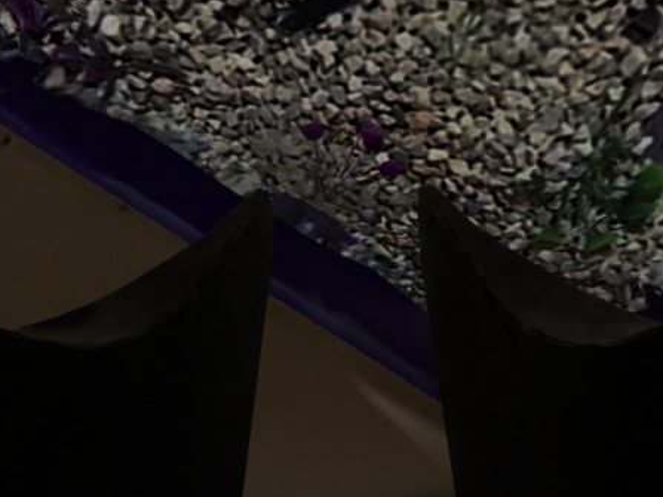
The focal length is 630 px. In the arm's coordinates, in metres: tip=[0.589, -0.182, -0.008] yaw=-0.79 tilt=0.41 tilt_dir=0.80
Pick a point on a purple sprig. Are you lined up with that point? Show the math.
Purple sprig: at (392, 169)
Where the gripper would land: (344, 125)
Gap right in the picture ≈ 0.013 m
Gap up in the picture ≈ -0.013 m
Picture right, in the arm's axes = (cos(yaw), sin(yaw)) = (cos(-0.79), sin(-0.79)) = (0.704, -0.710)
Picture up, in the arm's axes = (-sin(yaw), cos(yaw)) = (0.710, 0.704)
Move = gap right × picture right + gap up × picture up = 0.013 × (0.704, -0.710) + (-0.013) × (0.710, 0.704) = (0.000, -0.018) m
Target = tip + move = (0.589, -0.182) + (0.000, -0.018) = (0.589, -0.200) m
Length of the move = √(0.000² + (-0.018)²) = 0.018 m
Lined up (within 0.02 m)? 0.018 < 0.02, so yes
